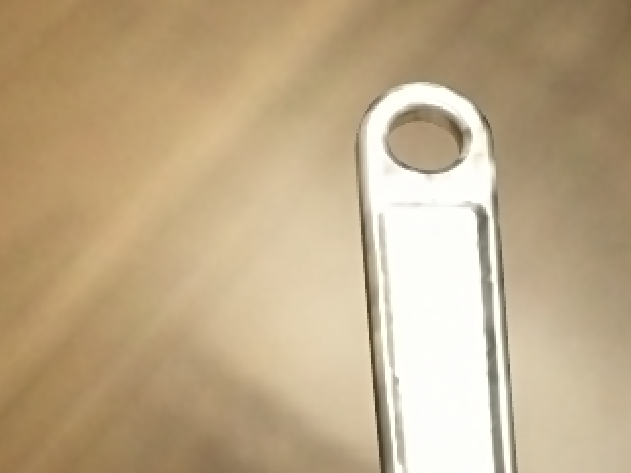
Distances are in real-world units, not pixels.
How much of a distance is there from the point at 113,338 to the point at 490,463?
3.69 inches

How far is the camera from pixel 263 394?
250 mm

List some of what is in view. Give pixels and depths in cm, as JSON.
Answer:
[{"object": "silver wrench", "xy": [464, 463], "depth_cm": 17.6}]

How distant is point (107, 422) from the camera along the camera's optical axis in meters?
0.246

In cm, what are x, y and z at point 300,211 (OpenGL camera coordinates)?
(-0.3, 0.4, -26.5)

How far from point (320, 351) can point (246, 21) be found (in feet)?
0.223

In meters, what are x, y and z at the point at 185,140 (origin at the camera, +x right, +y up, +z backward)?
(-0.024, 0.017, -0.270)

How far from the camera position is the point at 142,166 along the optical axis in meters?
0.267

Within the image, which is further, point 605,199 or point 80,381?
point 605,199

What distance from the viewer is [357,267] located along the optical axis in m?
0.262

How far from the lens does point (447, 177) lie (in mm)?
193

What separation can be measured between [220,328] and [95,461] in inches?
1.24

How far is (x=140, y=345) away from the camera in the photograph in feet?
0.827

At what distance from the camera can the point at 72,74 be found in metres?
0.274

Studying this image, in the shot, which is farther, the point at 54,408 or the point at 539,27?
the point at 539,27

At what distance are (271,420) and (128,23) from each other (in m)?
0.083

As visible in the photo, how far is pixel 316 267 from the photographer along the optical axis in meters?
0.261
